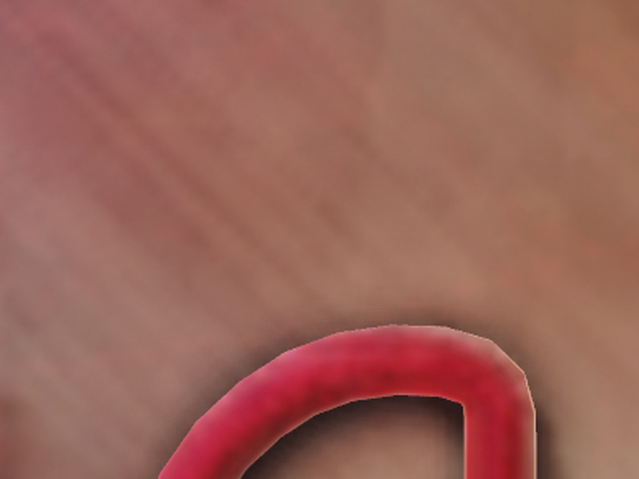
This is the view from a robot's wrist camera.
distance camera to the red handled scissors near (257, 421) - 10.2 centimeters.
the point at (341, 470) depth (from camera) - 10.9 centimeters.
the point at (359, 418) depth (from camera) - 11.0 centimeters.
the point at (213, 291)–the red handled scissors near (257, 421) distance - 1.8 centimeters.
